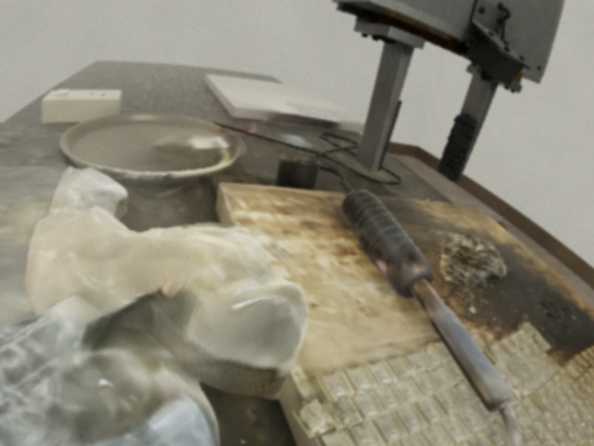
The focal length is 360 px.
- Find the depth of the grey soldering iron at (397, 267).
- It's 24.3 centimeters away.
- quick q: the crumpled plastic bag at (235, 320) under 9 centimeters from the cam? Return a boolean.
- false
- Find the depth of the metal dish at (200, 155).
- Maybe 47.4 centimeters.
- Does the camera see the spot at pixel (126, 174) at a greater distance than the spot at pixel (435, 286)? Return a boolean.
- true
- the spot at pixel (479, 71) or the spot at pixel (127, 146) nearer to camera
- The spot at pixel (479, 71) sits closer.
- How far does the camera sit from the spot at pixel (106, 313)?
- Depth: 16.8 centimeters.
